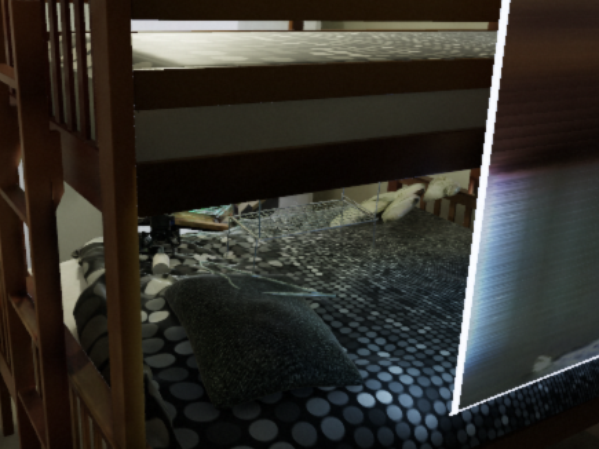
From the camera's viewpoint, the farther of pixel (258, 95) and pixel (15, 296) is pixel (15, 296).
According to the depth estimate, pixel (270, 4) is 4 ft from the camera.
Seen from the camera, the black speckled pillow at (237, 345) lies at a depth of 6 ft.
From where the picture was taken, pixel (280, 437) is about 6 ft away.
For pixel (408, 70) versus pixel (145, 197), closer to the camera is pixel (145, 197).
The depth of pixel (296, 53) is 5 ft.
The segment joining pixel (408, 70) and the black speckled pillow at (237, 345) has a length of 3 ft.
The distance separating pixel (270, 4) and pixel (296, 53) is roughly 1 ft.
